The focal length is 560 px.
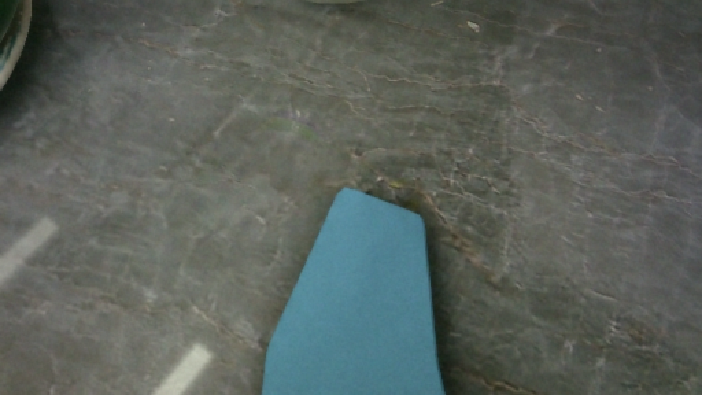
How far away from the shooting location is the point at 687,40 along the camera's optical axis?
283 mm

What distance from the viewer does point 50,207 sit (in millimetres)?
239

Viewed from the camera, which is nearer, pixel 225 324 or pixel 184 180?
pixel 225 324

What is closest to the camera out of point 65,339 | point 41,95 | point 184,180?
point 65,339

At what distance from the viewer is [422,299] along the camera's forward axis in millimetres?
200

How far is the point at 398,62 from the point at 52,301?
0.18 m

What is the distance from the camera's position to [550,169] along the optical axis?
0.25 meters

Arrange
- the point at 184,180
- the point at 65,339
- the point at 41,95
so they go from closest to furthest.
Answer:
the point at 65,339, the point at 184,180, the point at 41,95

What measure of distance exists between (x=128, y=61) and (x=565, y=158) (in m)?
0.21

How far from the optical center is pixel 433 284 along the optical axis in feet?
0.73

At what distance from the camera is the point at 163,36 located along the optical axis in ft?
0.93

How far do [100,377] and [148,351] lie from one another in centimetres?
1.9

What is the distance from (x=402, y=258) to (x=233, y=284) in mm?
68

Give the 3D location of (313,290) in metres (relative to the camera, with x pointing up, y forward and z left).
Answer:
(-0.035, 0.210, 0.014)

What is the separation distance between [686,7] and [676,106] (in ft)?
0.22

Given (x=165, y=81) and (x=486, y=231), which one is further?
(x=165, y=81)

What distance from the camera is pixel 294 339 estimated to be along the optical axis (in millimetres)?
202

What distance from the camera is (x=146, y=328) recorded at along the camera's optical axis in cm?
21.6

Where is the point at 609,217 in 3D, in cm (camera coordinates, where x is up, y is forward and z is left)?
(-0.8, 23.7, -10.9)

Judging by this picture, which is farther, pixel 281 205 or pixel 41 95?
pixel 41 95

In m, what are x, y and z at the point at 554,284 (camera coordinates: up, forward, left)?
(-0.035, 0.224, -0.081)

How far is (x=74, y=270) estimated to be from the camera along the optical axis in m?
0.23

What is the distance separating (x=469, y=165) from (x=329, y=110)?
6.9 cm
